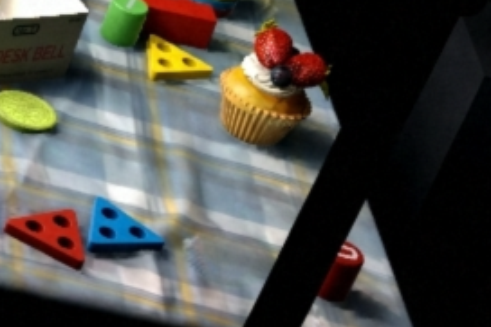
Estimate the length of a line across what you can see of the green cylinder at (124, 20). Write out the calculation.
True span: about 2.8 cm
Opposite edges: (106, 13), (142, 27)
Apparent span = sqrt((142 - 106)^2 + (27 - 13)^2) = 39 px
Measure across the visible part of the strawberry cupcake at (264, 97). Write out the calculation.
True span: about 7.4 cm
Opposite edges: (234, 135), (301, 54)
Apparent span = sqrt((301 - 234)^2 + (135 - 54)^2) = 105 px
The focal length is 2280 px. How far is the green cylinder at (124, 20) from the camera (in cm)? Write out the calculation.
Distance from the camera = focal length * true span / apparent span = 2280 * 2.8 / 39 = 163.7 cm
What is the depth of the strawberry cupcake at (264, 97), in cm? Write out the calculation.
Distance from the camera = focal length * true span / apparent span = 2280 * 7.4 / 105 = 160.7 cm
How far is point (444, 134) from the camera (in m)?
1.876
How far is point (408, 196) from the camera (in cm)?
192.0
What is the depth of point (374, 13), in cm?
233.8
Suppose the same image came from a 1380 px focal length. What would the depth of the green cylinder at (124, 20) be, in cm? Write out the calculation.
Distance from the camera = focal length * true span / apparent span = 1380 * 2.8 / 39 = 99.1 cm
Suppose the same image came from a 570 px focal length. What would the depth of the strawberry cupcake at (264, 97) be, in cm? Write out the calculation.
Distance from the camera = focal length * true span / apparent span = 570 * 7.4 / 105 = 40.2 cm
